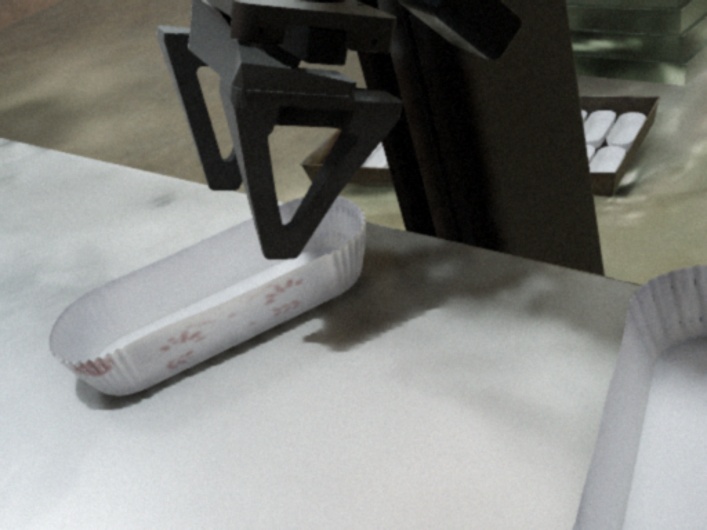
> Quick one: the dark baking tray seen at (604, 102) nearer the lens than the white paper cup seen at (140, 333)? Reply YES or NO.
NO
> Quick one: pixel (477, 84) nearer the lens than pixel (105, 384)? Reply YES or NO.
NO
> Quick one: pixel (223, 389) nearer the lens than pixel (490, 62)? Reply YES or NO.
YES
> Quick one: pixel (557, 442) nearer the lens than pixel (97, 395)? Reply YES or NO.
YES
